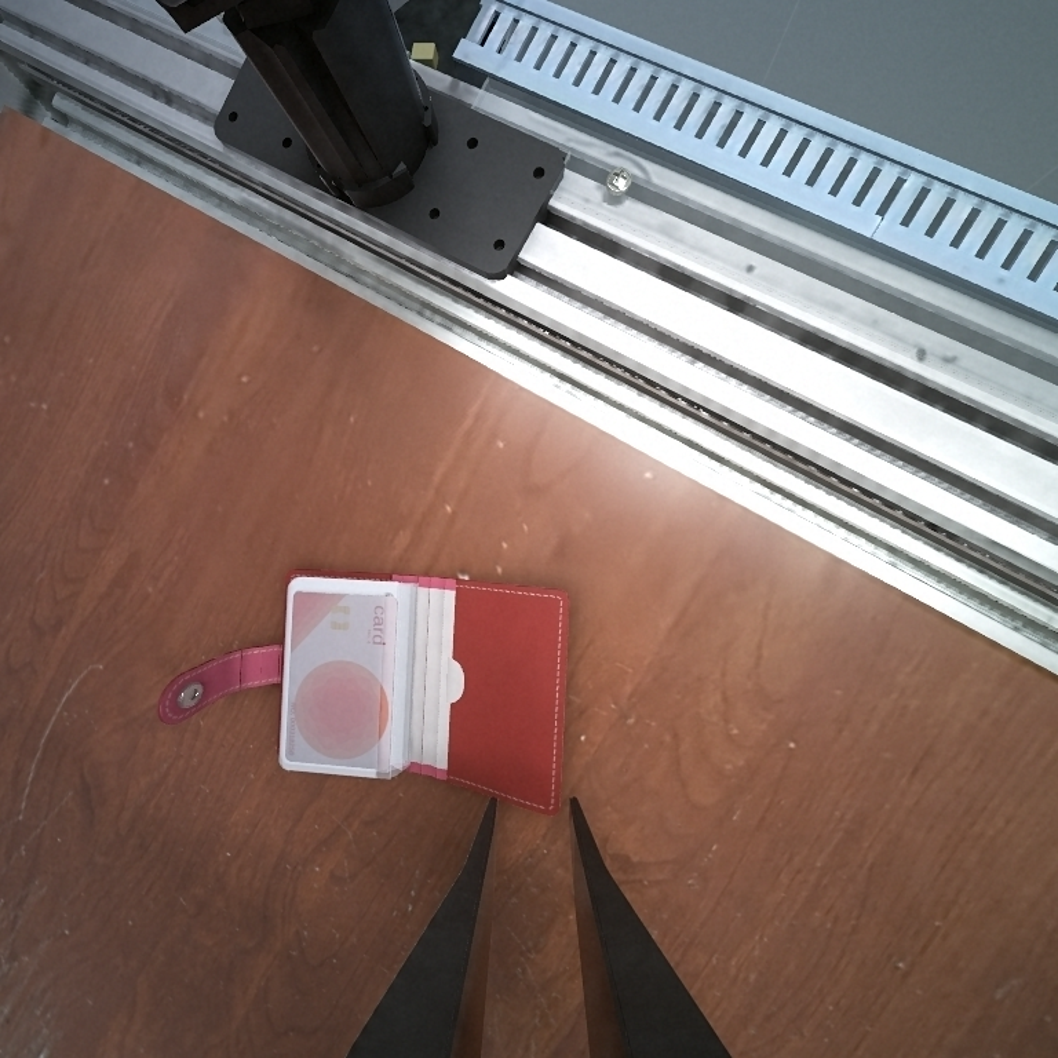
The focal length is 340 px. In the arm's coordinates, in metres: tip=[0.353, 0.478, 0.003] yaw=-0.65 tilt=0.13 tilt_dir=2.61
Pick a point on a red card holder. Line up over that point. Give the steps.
Red card holder: pixel (451, 717)
Going straight down, the gripper lands at: (540, 760)
Error right in the image ≈ -0.046 m
Error up in the image ≈ 0.011 m
Image right, in the arm's axes = (cos(yaw), sin(yaw)) = (cos(-0.65), sin(-0.65)) = (0.796, -0.605)
Image up, in the arm's axes = (-sin(yaw), cos(yaw)) = (0.605, 0.796)
Move = error right × image right + error up × image up = -0.046 × (0.796, -0.605) + 0.011 × (0.605, 0.796) = (-0.030, 0.037) m
Target = tip + move = (0.353, 0.478) + (-0.030, 0.037) = (0.323, 0.515) m
Distance to move = √((-0.030)² + 0.037²) = 0.048 m
Lined up already (within 0.02 m)? 0.048 ≥ 0.02, so no
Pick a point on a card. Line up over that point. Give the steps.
Card: pixel (389, 646)
Going straight down, the gripper lands at: (540, 760)
Error right in the image ≈ -0.075 m
Error up in the image ≈ 0.049 m
Image right, in the arm's axes = (cos(yaw), sin(yaw)) = (cos(-0.65), sin(-0.65)) = (0.796, -0.605)
Image up, in the arm's axes = (-sin(yaw), cos(yaw)) = (0.605, 0.796)
Move = error right × image right + error up × image up = -0.075 × (0.796, -0.605) + 0.049 × (0.605, 0.796) = (-0.030, 0.084) m
Target = tip + move = (0.353, 0.478) + (-0.030, 0.084) = (0.323, 0.562) m
Distance to move = √((-0.030)² + 0.084²) = 0.089 m
Lined up already (within 0.02 m)? 0.089 ≥ 0.02, so no
